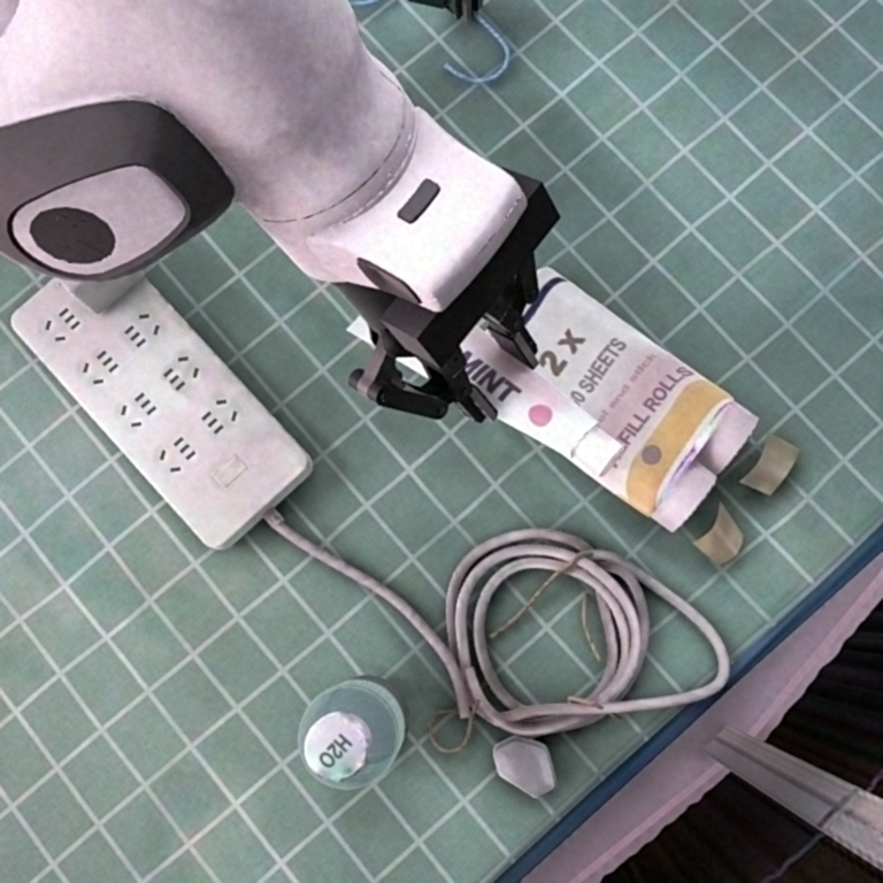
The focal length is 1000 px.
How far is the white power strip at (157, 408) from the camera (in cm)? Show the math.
Real size ≈ 9.0 cm
Opposite edges: (117, 445), (217, 356)
Size in pixels = √((217 − 117)² + (445 − 356)²) = 134 px
Depth = focal length × real size / size in pixels = 1000 × 9.0 / 134 = 67.2 cm
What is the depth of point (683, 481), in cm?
64.1
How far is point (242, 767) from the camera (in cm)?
66.5
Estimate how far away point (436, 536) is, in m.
0.687
